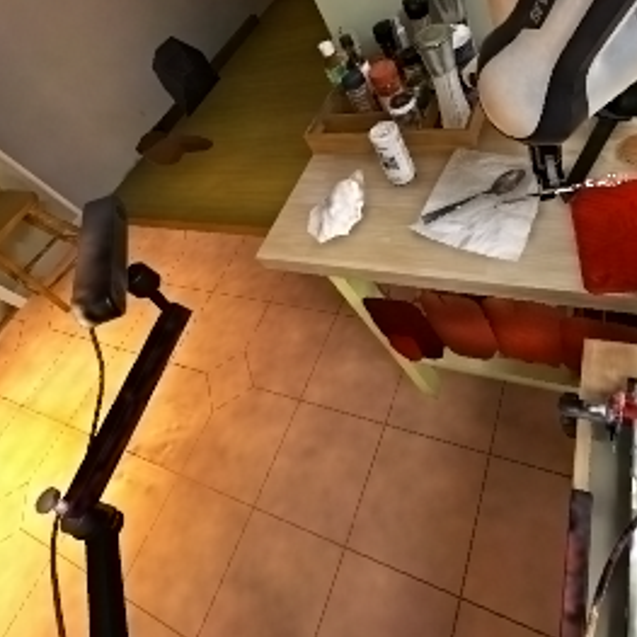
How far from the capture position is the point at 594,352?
0.542 metres

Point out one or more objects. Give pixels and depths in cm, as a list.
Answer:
- crumpled tissue (323, 221): 79.1 cm
- white napkin (502, 231): 62.4 cm
- hanging red oven mitt (391, 320): 91.9 cm

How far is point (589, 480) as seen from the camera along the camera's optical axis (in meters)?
0.493

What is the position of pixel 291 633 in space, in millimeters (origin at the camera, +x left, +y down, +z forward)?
(3, 819, 1474)

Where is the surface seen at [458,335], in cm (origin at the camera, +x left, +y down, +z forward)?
(-31.9, 1.2, 89.3)

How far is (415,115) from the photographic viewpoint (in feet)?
2.448

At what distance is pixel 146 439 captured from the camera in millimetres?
2082

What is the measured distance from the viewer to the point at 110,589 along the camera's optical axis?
1.636 feet

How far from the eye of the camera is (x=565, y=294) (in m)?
0.550

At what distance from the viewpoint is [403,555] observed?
139.0 centimetres

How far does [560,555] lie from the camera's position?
1.178 meters

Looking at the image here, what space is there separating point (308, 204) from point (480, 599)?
1.109m

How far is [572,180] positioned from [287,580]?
1408mm
